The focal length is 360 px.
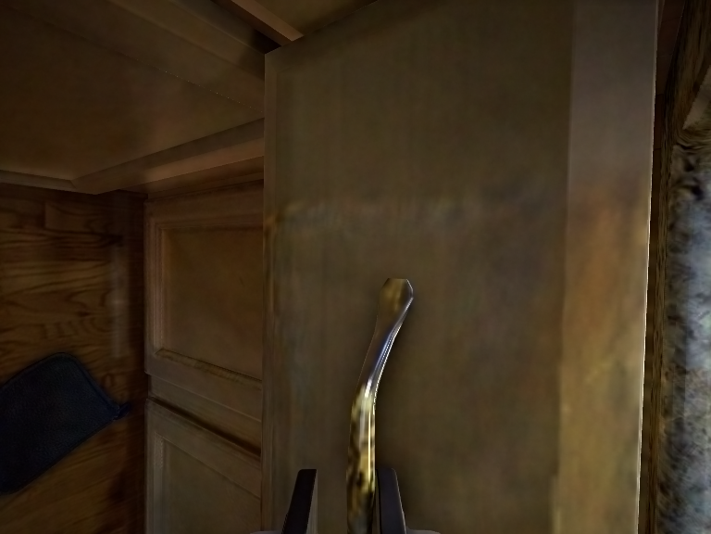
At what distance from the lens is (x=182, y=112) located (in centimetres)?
28.5

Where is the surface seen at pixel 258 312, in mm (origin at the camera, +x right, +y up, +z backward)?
(-134, -64, -506)

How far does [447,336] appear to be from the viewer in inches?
4.72

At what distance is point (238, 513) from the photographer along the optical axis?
0.540 meters

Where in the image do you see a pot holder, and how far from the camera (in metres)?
(53, 411), 0.680 metres

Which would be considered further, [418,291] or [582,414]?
[418,291]

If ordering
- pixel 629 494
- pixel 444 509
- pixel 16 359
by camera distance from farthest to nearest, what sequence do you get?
pixel 16 359 > pixel 444 509 > pixel 629 494

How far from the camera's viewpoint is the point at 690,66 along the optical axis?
16.9cm

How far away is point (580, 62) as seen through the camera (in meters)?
0.097

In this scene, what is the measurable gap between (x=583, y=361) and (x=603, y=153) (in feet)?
0.183

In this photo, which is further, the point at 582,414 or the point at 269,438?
the point at 269,438

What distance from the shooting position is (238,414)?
0.554 metres

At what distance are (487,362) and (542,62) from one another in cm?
8.8

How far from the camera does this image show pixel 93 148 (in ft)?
1.267

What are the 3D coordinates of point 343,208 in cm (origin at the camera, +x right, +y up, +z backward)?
(-0.5, 2.3, -14.5)

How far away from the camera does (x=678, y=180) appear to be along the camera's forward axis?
23.2cm

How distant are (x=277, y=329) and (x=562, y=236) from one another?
12.1cm
